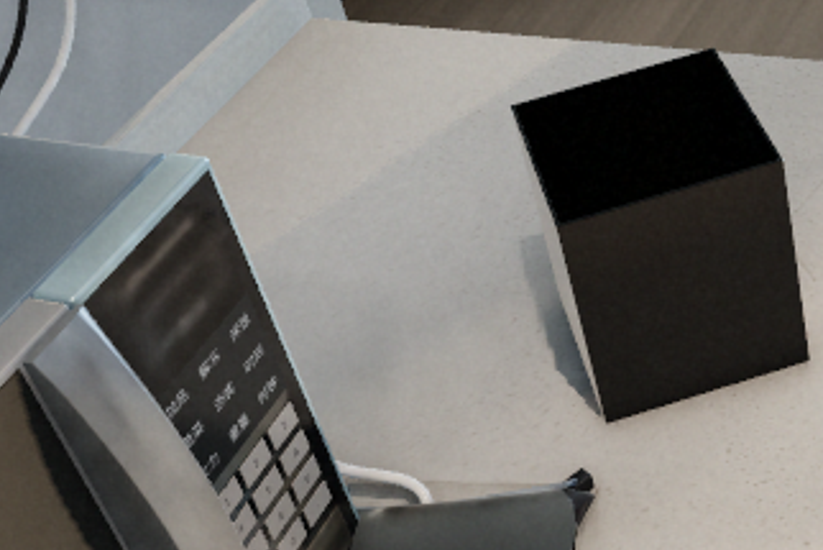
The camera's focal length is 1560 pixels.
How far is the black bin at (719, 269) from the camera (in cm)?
93.6
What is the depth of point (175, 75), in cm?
125.4
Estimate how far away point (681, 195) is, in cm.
84.7
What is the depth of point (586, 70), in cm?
124.5
